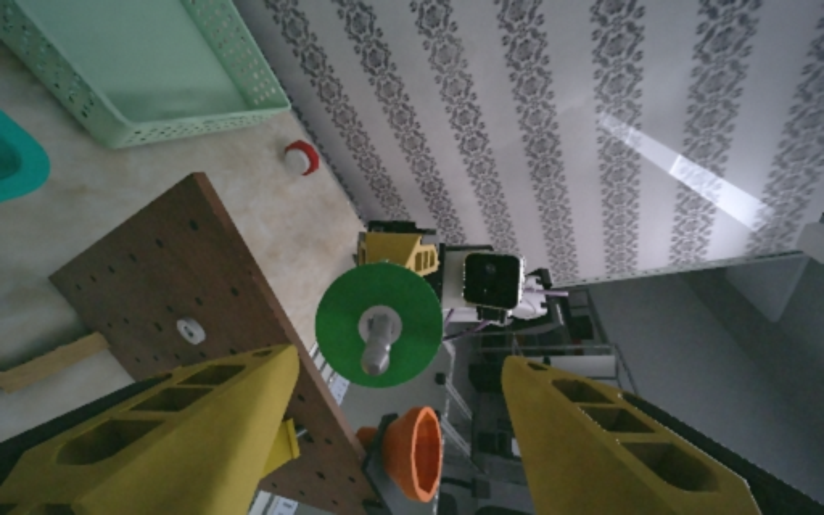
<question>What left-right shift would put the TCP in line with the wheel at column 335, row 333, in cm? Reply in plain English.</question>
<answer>About 3 centimetres to the left.</answer>
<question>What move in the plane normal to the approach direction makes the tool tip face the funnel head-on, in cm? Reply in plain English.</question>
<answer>0 centimetres to the right and 11 centimetres down to line up with the funnel.</answer>
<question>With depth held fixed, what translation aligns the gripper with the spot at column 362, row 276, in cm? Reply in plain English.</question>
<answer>Correction is 2 centimetres to the left and 3 centimetres up.</answer>
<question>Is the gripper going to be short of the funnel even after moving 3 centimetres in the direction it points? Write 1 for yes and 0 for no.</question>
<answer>0</answer>
